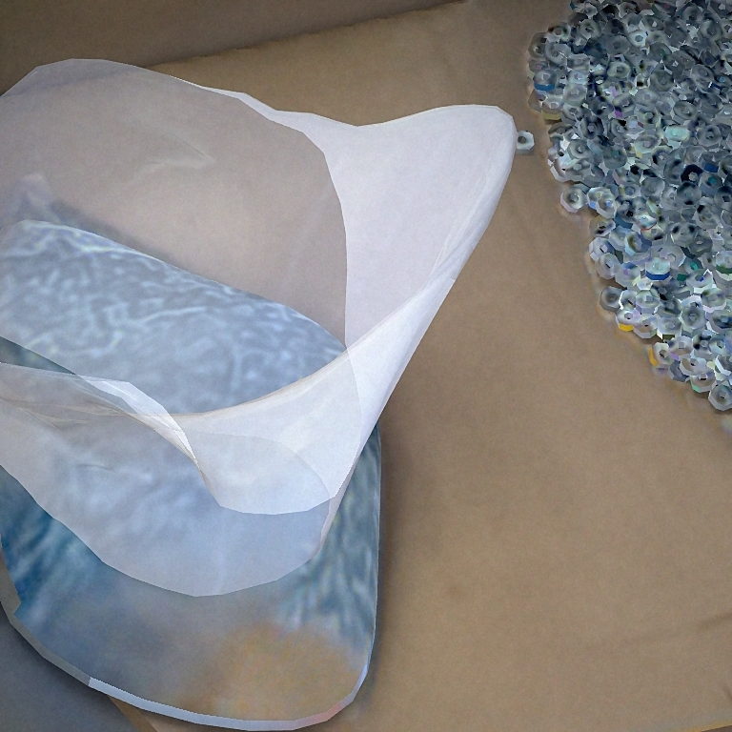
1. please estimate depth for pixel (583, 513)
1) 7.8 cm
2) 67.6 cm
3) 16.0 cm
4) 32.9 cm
2
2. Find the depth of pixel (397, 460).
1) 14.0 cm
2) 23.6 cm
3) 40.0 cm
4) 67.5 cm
4
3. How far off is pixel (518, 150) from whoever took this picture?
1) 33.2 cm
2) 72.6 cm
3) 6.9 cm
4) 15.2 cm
2
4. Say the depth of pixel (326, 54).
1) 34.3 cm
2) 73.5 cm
2
